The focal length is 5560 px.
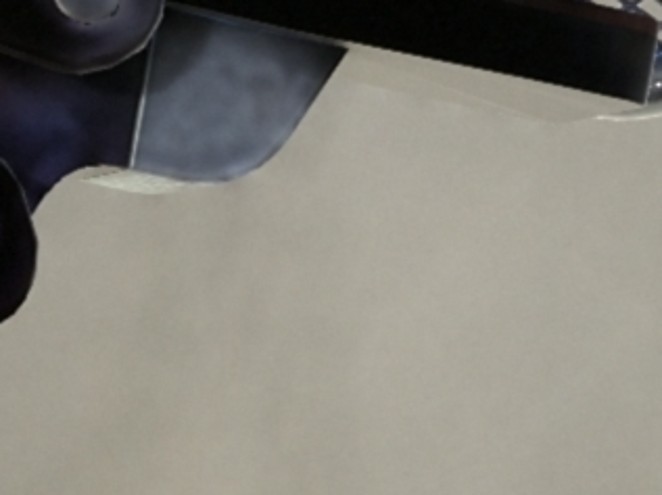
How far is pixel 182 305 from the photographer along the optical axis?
64.0 centimetres

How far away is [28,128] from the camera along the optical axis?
1.313 feet

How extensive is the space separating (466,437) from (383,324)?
19 mm

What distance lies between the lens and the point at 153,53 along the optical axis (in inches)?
15.88

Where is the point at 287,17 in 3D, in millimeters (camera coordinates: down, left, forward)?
(-17, 3, 403)

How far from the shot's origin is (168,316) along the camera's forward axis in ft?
2.102

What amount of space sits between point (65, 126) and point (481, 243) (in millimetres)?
213

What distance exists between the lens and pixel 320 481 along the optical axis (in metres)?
0.619

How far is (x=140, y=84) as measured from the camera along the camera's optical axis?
403 mm

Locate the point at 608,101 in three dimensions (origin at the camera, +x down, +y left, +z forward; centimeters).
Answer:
(-1.1, -2.1, 41.2)

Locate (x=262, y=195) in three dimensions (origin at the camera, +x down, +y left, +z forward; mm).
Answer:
(-6, 8, 635)

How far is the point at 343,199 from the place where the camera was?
2.056 ft

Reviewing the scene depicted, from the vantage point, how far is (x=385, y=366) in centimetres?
61.6

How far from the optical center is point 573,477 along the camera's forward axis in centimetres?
59.4

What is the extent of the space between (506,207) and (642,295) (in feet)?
0.076
